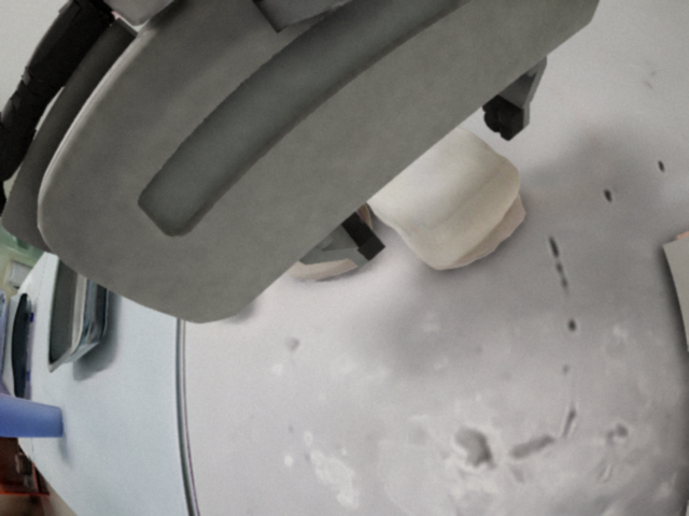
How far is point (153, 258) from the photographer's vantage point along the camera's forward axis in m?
0.065

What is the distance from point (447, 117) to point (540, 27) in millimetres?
49

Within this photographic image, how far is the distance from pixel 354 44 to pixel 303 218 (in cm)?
4.5

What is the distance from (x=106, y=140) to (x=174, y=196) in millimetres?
21

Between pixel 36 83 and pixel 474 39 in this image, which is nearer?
pixel 36 83

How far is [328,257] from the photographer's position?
0.117 m

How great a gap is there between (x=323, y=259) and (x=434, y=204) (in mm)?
58

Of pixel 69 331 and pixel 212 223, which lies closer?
pixel 212 223

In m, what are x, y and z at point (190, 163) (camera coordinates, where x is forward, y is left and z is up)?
(0.057, 0.031, 0.019)

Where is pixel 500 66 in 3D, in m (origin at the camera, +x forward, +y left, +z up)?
(0.074, -0.046, 0.057)

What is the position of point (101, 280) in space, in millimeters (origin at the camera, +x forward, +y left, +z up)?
(60, 58, -5)

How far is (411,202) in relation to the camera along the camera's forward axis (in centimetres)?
14.2

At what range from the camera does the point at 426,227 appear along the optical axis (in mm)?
138

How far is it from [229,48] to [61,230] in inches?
1.90

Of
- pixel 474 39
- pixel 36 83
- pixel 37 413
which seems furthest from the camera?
pixel 37 413

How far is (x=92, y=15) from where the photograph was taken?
0.031m

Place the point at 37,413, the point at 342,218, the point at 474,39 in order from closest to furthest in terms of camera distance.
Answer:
the point at 474,39
the point at 342,218
the point at 37,413

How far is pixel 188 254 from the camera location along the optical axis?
0.231 ft

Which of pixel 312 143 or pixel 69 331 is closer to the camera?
pixel 312 143

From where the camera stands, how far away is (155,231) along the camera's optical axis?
61 millimetres

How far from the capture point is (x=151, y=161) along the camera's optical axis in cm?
4.9

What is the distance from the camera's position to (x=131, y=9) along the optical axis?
0.029 metres
